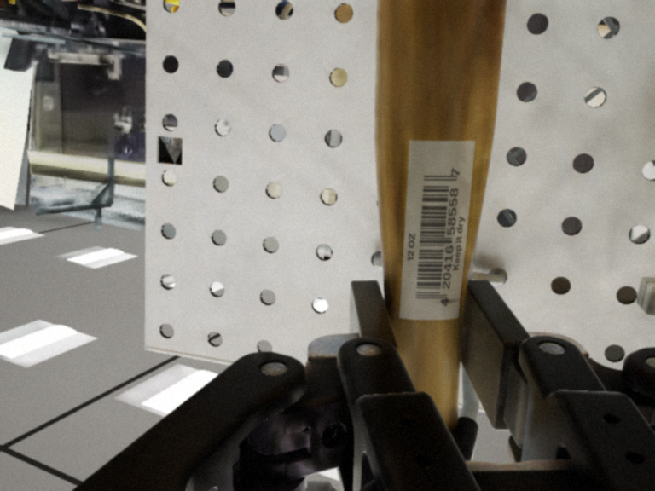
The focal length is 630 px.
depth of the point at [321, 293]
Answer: 11.3 inches
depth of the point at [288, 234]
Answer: 11.2 inches
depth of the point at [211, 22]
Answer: 10.6 inches
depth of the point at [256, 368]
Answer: 4.5 inches
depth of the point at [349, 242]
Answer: 11.0 inches
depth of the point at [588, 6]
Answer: 9.3 inches
